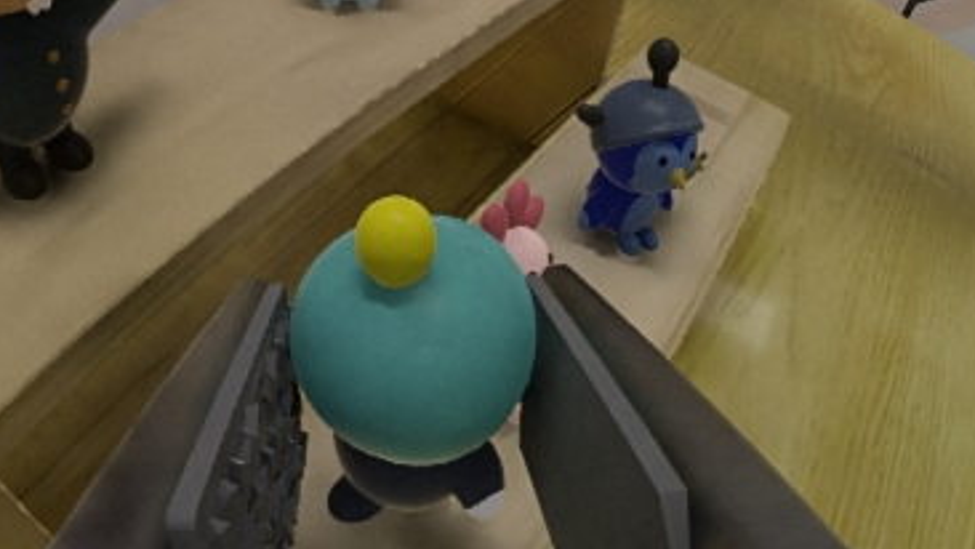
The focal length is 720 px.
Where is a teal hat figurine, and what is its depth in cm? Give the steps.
Location: (438, 393)
Opposite edges: (293, 361), (532, 361)
Size in pixels = 532 - 293 = 239 px
Real size ≈ 2.6 cm
Depth = focal length × real size / size in pixels = 720 × 2.6 / 239 = 7.8 cm
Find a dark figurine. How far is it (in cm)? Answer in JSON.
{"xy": [6, 75], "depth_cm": 8.5}
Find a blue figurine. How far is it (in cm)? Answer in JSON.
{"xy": [640, 147], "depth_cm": 15.3}
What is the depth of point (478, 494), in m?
0.10
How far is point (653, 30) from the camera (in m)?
0.35
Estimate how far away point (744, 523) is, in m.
0.04
